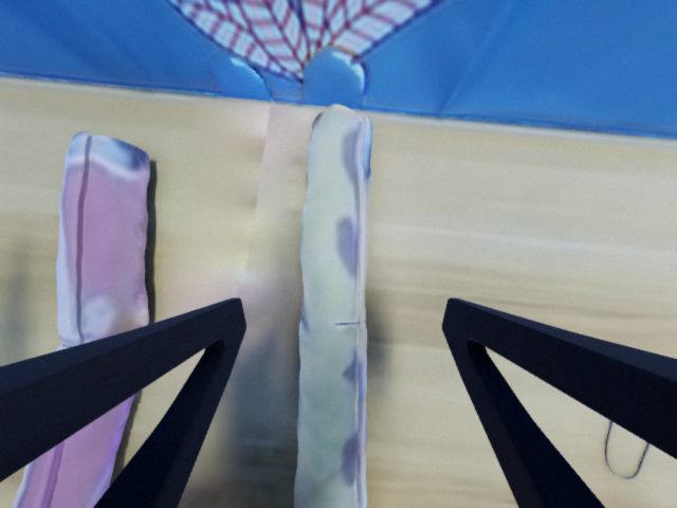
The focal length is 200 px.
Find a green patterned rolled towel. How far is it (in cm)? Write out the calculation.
Location: (327, 230)
Opposite edges: (302, 305), (364, 306)
Size in the image = sqrt((364 - 302)**2 + (306 - 305)**2) = 62 px
True size ~ 3.9 cm
Distance = focal length * true size / size in the image = 200 * 3.9 / 62 = 12.6 cm
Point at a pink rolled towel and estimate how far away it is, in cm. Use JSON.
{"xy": [90, 240], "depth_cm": 12.6}
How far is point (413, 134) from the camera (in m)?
0.167
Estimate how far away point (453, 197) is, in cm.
16.3
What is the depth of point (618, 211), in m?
0.163
